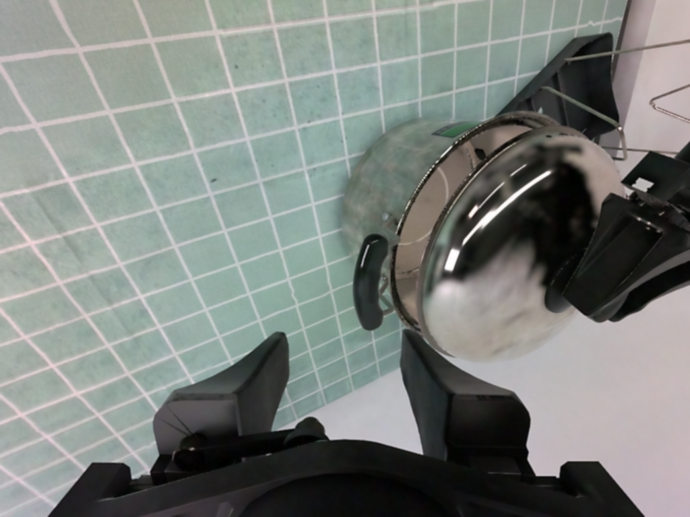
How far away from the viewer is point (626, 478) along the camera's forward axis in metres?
0.37

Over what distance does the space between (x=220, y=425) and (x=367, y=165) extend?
0.903ft

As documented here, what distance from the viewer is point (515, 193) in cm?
20.8

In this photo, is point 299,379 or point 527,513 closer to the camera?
point 527,513

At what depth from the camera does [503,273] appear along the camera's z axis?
22.0 centimetres

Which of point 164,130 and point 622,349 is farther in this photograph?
point 622,349

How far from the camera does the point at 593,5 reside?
396 millimetres

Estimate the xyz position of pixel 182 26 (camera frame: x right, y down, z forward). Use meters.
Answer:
(-0.122, -0.174, 0.243)

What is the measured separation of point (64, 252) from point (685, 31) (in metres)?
0.86

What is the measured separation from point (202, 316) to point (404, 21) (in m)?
0.36

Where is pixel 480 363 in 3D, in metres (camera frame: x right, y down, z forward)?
(0.118, 0.091, 0.281)

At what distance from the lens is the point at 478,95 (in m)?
0.38

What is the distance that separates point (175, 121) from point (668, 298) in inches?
32.07

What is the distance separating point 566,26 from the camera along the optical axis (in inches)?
15.42

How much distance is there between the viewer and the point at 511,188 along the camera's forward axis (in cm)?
20.9

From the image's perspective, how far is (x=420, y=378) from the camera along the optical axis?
5.07 inches

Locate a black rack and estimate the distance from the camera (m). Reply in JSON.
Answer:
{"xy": [554, 88], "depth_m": 0.422}

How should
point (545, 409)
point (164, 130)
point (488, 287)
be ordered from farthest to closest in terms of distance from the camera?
point (545, 409)
point (164, 130)
point (488, 287)
